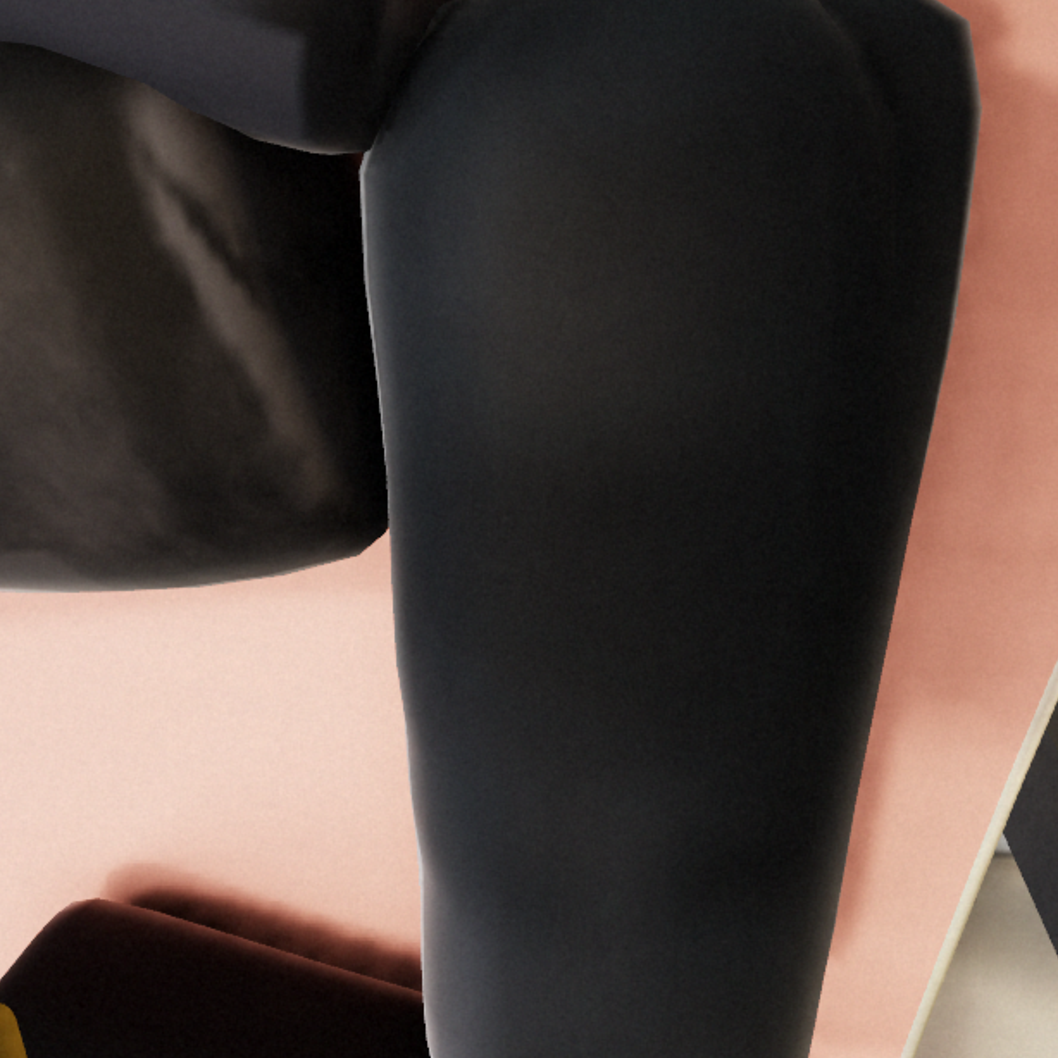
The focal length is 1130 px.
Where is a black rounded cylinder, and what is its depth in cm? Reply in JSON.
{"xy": [617, 717], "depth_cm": 13.7}
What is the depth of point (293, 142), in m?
0.116
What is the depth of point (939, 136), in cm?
12.2
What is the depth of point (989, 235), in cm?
16.3
